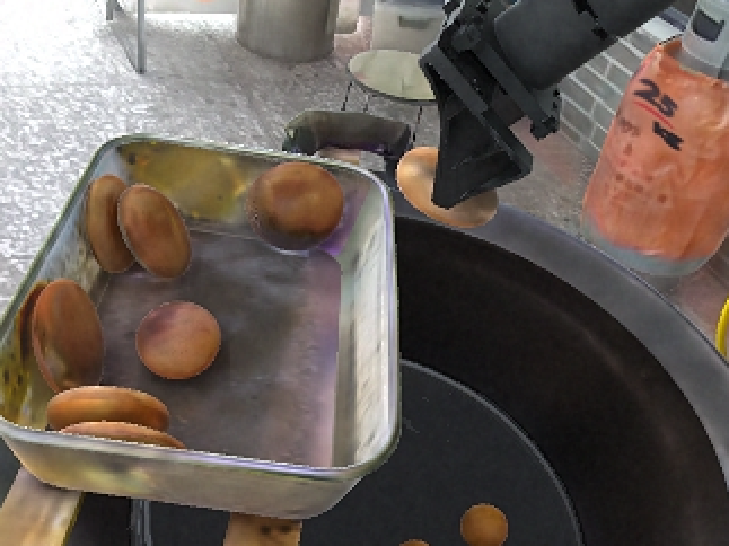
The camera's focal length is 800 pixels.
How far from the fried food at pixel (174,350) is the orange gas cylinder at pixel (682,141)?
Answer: 56.1 in
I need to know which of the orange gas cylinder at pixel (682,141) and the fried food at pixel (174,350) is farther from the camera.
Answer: Looks like the orange gas cylinder.
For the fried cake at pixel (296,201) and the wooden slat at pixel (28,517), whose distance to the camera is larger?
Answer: The fried cake is farther.
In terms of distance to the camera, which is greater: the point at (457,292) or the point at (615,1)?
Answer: The more distant is the point at (457,292).
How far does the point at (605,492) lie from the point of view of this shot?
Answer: It's 30.0 in away.
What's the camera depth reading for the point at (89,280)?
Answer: 24.2 in.
